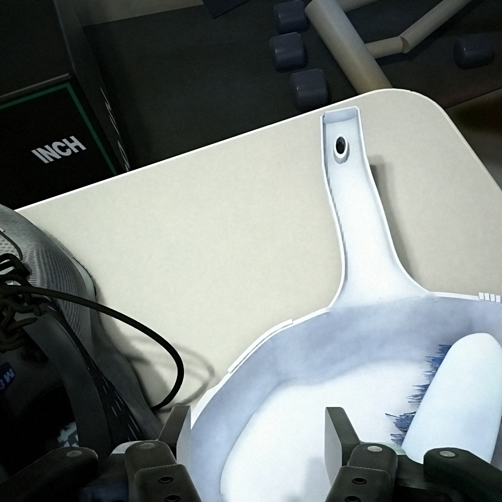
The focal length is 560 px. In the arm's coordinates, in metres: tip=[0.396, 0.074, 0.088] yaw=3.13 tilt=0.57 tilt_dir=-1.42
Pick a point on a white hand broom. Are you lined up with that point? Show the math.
White hand broom: at (464, 380)
Where the gripper would land: (280, 484)
Gap right in the picture ≈ 0.095 m
Gap up in the picture ≈ 0.038 m
Picture right, in the arm's axes = (cos(yaw), sin(yaw)) = (cos(3.13), sin(3.13)) = (-1.000, 0.012)
Picture up, in the arm's axes = (-sin(yaw), cos(yaw)) = (-0.012, -1.000)
Move = gap right * picture right + gap up * picture up = 0.095 * (-1.000, 0.012) + 0.038 * (-0.012, -1.000) = (-0.095, -0.037) m
New position = tip + move = (0.396, 0.074) + (-0.095, -0.037) = (0.301, 0.037) m
Distance to move = sqrt((-0.095)^2 + (-0.037)^2) = 0.102 m
Lined up (within 0.02 m)? 0.102 >= 0.02, so no
